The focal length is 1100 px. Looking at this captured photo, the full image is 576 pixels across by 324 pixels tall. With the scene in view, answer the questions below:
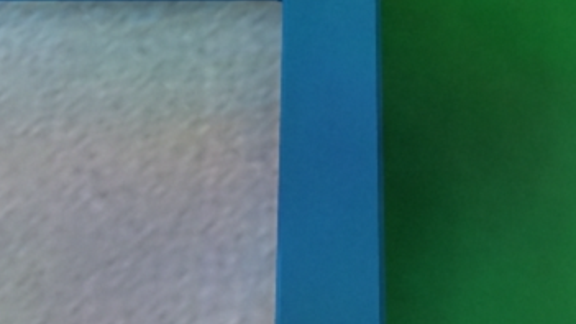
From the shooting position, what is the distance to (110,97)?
0.33 m

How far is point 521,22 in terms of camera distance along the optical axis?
13.46 inches

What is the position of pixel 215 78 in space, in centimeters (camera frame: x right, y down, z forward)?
(-2.1, -2.5, 33.0)

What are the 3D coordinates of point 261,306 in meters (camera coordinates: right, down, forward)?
(-0.007, 0.039, 0.300)

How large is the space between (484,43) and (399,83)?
0.098ft

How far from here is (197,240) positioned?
0.31m

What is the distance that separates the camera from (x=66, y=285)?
1.003 feet

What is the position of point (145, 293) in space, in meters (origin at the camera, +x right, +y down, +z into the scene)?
(-0.039, 0.036, 0.303)

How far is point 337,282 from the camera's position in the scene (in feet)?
0.67

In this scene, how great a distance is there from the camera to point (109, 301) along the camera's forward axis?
0.994ft

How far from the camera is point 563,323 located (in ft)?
0.99

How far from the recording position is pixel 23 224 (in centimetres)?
31.4

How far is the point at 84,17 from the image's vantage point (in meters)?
0.34

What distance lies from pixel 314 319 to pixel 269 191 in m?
0.12

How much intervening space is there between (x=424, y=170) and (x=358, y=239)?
0.12 meters

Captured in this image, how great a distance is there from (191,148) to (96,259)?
0.137 feet

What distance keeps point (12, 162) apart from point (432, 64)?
5.04 inches

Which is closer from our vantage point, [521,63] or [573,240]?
[573,240]

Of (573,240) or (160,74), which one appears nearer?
(573,240)
